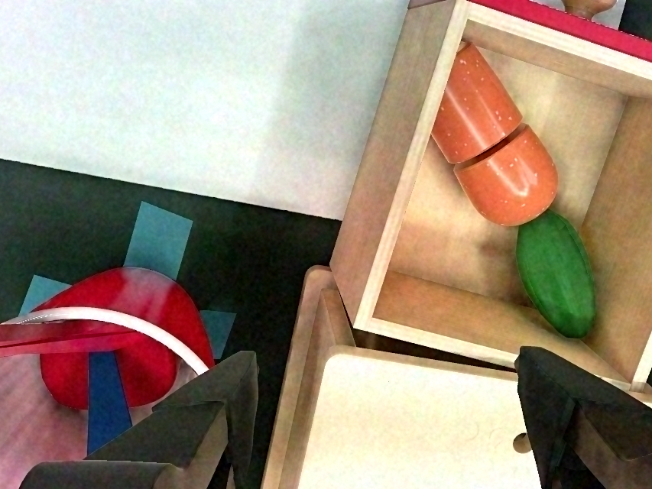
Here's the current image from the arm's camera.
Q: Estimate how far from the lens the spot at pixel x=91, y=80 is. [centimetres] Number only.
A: 34.9
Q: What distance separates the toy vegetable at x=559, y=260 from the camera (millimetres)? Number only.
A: 340
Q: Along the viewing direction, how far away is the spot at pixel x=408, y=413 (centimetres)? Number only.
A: 28.5
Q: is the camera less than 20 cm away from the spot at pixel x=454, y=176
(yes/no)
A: No
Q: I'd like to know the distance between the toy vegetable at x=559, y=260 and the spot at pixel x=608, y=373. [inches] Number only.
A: 2.1
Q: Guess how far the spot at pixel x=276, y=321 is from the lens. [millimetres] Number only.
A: 389
